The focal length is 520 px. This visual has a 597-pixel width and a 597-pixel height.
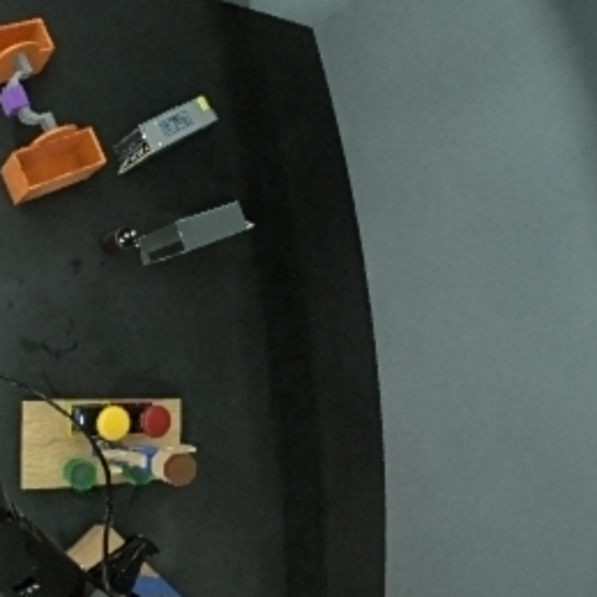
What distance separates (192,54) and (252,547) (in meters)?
0.811

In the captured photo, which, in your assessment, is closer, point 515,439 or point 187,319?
point 187,319

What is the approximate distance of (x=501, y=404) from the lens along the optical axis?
842mm

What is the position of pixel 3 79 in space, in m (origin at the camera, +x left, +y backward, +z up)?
(0.370, -0.557, 0.287)

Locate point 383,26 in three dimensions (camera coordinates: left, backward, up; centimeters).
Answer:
(-19.3, -91.4, 50.3)

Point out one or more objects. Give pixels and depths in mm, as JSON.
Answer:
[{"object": "power supply", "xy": [174, 132], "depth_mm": 632}]

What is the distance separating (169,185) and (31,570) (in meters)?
0.583

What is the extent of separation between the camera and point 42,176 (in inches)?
23.39

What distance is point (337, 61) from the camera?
1008mm

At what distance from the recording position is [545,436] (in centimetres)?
78.5

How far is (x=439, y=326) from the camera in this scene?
36.34 inches

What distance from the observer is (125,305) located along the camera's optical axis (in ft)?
2.184

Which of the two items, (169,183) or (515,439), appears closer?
(169,183)

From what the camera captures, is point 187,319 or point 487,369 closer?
point 187,319

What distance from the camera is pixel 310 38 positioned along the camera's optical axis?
1024 mm

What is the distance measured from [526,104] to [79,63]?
27.21 inches

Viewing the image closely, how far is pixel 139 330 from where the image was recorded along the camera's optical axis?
677 mm

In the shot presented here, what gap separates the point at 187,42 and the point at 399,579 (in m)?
1.105
